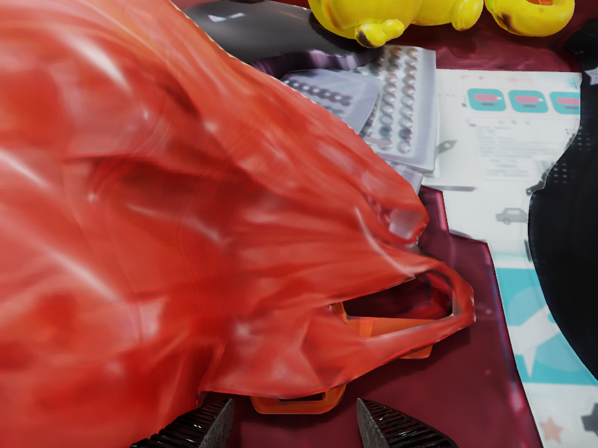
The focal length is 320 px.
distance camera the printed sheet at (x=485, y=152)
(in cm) 24.0 centimetres
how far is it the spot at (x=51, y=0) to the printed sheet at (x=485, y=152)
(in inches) 10.3 inches
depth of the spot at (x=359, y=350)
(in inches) 6.6 inches
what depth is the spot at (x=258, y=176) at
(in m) 0.164 metres
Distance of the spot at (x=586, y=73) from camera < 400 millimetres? yep
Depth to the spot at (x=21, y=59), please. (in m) 0.113 metres
